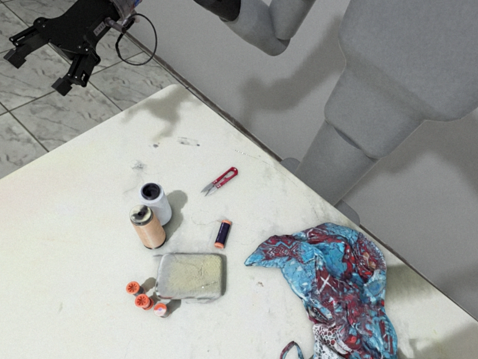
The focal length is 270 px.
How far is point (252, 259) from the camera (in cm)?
55.3
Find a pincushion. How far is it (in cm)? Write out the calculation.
Location: (175, 281)
Edge pixels: (156, 276), (223, 277)
Size in the image = √((223 - 156)² + (277 - 276)²) = 67 px
Actual size ≈ 11.7 cm
Distance = focal length × actual size / size in the image = 270 × 11.7 / 67 = 47.1 cm
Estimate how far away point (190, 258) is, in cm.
50.6
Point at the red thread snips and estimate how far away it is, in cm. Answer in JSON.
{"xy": [207, 187], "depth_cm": 61.5}
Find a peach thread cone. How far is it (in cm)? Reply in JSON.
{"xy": [143, 227], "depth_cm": 44.1}
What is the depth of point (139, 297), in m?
0.440
